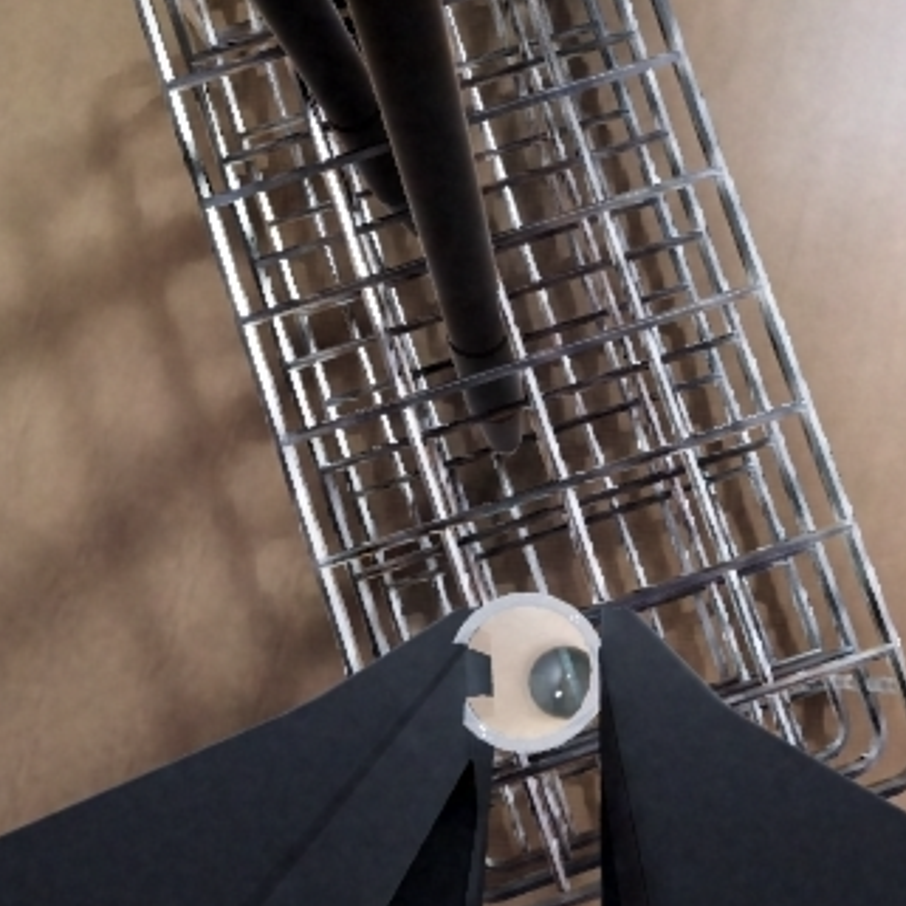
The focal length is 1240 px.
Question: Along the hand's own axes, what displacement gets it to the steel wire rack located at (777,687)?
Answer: Right by 25 mm, then down by 20 mm, then forward by 25 mm

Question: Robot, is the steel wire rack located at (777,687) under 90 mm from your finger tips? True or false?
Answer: True

